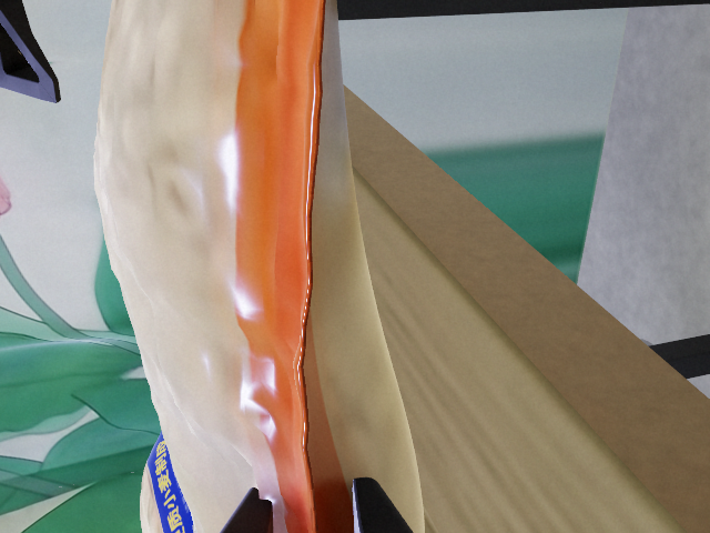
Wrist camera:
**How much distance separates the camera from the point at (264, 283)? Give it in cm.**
Somewhere near 9.1 centimeters.

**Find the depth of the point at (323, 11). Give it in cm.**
Its depth is about 7.1 centimeters.

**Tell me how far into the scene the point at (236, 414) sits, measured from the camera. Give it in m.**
About 0.102 meters.

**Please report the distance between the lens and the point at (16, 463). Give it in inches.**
Looks like 36.1 inches.

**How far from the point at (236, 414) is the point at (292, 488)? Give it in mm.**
It's about 12 millimeters.

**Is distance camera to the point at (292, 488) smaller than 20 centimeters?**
yes

